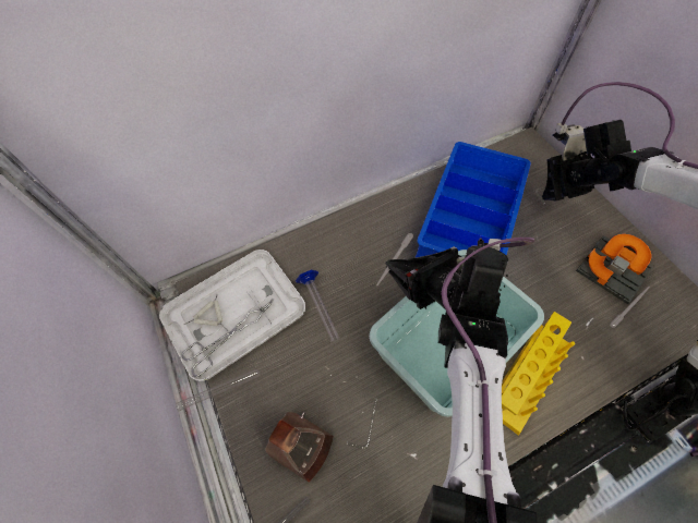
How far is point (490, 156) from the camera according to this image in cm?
106.4

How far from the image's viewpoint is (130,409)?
27.34 inches

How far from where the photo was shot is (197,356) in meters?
0.89

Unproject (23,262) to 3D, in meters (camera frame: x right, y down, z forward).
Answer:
(-0.471, 0.001, 0.583)

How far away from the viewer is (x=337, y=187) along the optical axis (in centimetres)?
106.7

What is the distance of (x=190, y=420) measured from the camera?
0.90 m

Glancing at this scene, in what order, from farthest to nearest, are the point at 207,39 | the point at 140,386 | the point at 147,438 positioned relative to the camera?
1. the point at 140,386
2. the point at 147,438
3. the point at 207,39

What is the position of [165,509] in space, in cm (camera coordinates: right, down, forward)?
(-29.8, 40.3, 65.5)

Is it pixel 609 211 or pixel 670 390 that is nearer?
pixel 670 390

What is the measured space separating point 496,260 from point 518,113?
834mm

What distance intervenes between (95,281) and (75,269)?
0.209 ft

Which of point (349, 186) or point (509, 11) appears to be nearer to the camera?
point (509, 11)

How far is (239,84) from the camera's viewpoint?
2.305 feet

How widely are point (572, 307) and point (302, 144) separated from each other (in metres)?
0.72

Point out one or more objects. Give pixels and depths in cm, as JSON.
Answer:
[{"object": "white plastic tray", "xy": [280, 316], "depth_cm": 93.1}, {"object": "gray ridged block", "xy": [620, 281], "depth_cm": 94.5}, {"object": "yellow test tube rack", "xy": [520, 385], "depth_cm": 76.2}]

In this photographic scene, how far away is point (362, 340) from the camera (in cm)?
90.9

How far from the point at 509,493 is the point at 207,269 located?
837 millimetres

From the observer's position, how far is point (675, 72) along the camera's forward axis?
2.763 ft
